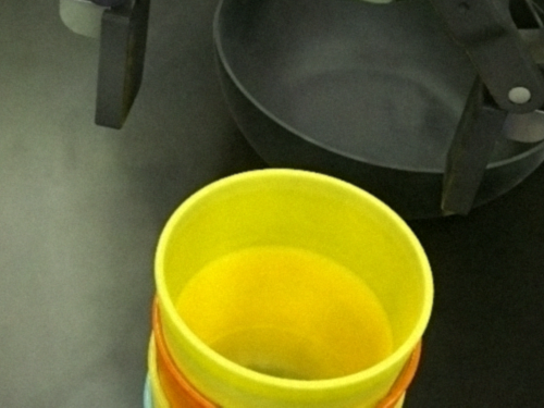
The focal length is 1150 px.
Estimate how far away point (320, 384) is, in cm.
29.1
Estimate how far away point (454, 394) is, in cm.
46.9
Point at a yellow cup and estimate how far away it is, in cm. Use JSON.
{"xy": [312, 322], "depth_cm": 37.6}
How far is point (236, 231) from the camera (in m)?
0.354
